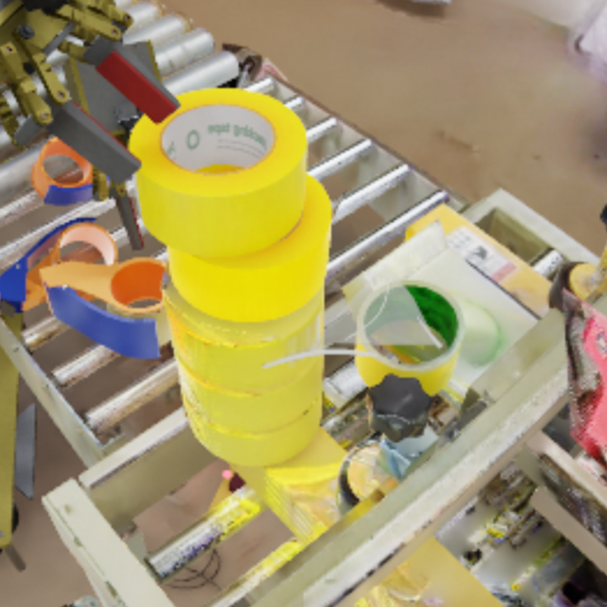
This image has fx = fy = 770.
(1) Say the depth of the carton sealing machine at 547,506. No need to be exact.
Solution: around 61 centimeters
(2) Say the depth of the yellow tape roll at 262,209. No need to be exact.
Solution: around 49 centimeters
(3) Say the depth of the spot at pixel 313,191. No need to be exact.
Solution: around 56 centimeters
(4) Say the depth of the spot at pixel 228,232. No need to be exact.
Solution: around 49 centimeters
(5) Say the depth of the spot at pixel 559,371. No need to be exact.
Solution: around 54 centimeters
